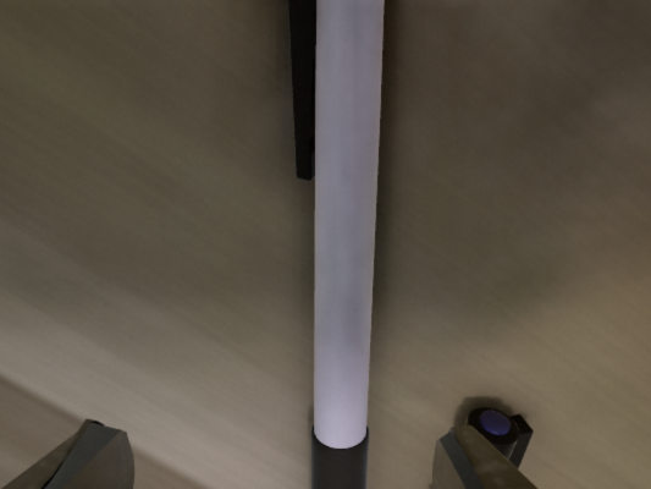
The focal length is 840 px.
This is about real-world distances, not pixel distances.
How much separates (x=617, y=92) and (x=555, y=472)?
8.1 cm

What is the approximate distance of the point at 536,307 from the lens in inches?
5.87

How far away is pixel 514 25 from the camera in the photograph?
123 millimetres

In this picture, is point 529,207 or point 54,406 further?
point 54,406

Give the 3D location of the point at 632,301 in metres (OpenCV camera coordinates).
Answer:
(0.053, 0.010, 0.148)

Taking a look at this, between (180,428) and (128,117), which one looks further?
(180,428)

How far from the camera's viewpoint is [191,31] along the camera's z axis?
4.90 inches

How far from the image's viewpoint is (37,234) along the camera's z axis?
14.4cm

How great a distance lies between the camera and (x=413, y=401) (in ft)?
0.529

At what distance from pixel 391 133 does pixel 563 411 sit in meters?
0.067

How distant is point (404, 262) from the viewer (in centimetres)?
14.5

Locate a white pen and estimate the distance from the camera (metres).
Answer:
(323, 84), 0.119 metres

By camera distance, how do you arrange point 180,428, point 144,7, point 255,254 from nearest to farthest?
point 144,7 → point 255,254 → point 180,428

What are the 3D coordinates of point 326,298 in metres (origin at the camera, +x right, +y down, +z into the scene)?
(0.000, 0.009, 0.138)

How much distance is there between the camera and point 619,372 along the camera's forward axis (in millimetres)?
156

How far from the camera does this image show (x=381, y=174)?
0.446 ft

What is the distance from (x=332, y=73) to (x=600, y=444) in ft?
0.313
